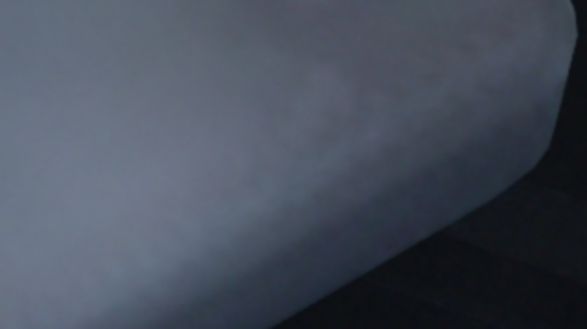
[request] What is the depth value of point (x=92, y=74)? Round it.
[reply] 55 centimetres
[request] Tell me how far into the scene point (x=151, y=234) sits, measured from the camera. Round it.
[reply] 53 centimetres
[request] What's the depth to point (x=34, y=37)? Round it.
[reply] 55 centimetres
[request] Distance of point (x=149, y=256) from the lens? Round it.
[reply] 53 centimetres
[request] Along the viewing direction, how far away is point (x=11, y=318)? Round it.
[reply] 53 centimetres
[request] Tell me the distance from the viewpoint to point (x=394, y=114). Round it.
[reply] 55 centimetres
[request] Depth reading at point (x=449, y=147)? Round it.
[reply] 56 centimetres
